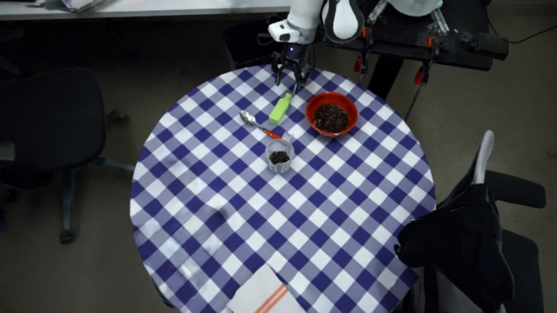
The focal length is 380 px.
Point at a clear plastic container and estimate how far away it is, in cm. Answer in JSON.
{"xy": [285, 146], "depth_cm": 112.8}
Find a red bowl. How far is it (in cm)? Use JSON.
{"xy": [334, 99], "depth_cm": 124.4}
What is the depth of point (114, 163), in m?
1.796
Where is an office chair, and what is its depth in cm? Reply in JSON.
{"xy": [526, 194], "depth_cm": 122.8}
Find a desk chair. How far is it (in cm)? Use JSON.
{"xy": [63, 102], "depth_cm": 155.3}
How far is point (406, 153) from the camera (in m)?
1.194
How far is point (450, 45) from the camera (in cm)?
122.6
